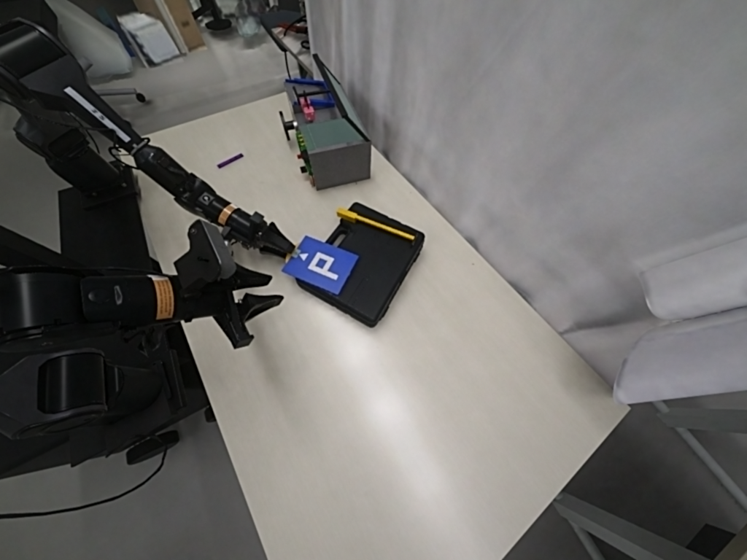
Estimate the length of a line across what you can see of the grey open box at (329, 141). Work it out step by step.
Physical span ≈ 33.8 cm
Endpoints: (296, 78), (351, 182)
Apparent span = √((351 − 296)² + (182 − 78)²) = 118 px
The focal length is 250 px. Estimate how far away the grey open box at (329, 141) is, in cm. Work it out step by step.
Distance = focal length × physical span ÷ apparent span = 250 × 33.8 ÷ 118 = 71.6 cm
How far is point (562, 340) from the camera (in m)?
0.57
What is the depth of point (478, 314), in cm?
58.8
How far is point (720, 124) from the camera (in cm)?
26.0
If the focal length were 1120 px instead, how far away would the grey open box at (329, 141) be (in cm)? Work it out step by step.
Distance = focal length × physical span ÷ apparent span = 1120 × 33.8 ÷ 118 = 320.8 cm
